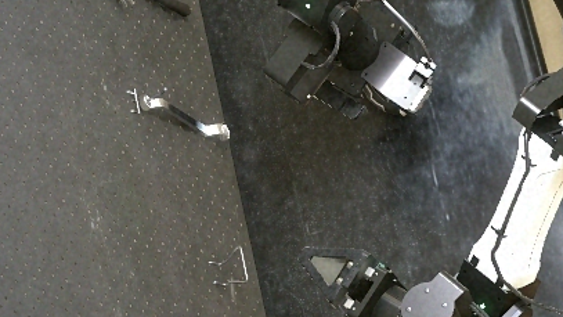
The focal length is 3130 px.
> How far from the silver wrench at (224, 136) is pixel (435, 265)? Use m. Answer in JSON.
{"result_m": 0.31}
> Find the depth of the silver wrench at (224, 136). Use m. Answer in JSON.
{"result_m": 3.78}
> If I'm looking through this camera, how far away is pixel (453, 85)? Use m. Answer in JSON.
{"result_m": 3.76}
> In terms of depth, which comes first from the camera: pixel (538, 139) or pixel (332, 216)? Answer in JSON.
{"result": "pixel (538, 139)"}
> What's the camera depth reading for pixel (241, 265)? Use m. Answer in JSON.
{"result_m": 3.73}
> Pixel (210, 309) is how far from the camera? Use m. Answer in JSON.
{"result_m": 3.62}
